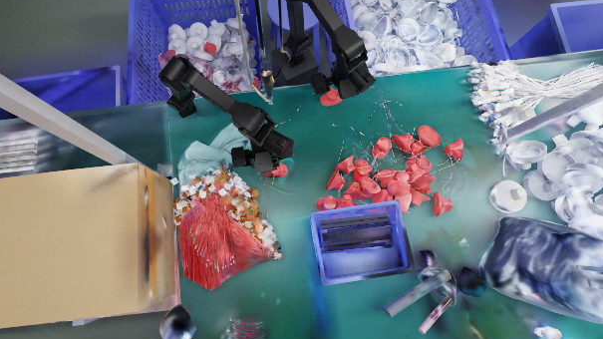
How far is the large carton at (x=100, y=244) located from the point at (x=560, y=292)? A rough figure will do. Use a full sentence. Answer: Measured point to point, the large carton at (x=100, y=244) and the point at (x=560, y=292) are 50 inches apart.
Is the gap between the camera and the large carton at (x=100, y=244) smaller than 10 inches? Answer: No.
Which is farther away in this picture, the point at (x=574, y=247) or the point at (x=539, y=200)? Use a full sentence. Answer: As for the point at (x=574, y=247) and the point at (x=539, y=200), the farther away is the point at (x=539, y=200).
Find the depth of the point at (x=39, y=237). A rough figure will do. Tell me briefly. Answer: The depth of the point at (x=39, y=237) is 34 inches.
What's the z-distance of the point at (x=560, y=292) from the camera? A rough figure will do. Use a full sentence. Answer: The distance from the camera to the point at (x=560, y=292) is 41 inches.
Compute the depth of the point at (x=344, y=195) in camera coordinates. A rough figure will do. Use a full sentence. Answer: From the viewpoint of this photo, the point at (x=344, y=195) is 46 inches away.
